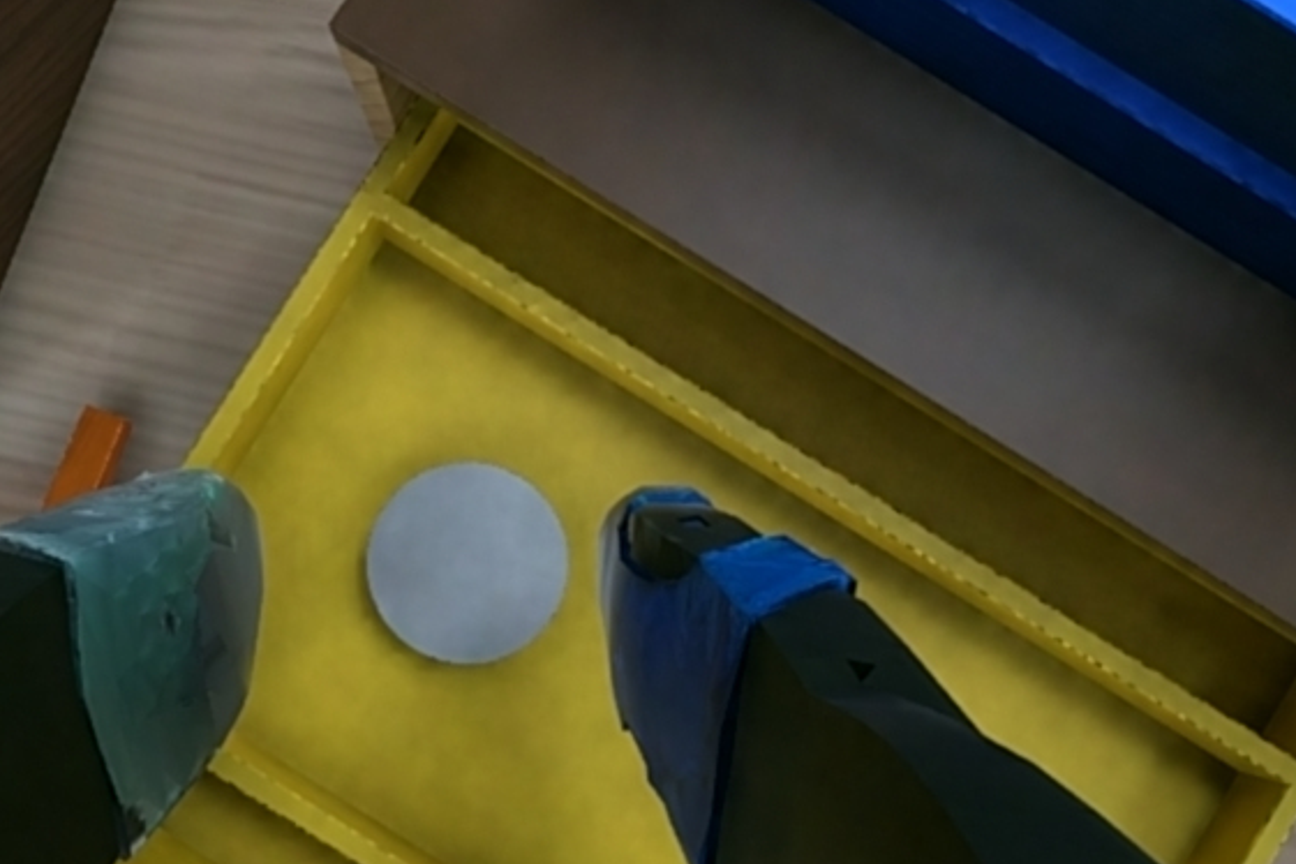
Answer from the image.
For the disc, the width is 2.4cm.
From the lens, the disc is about 14.6cm away.
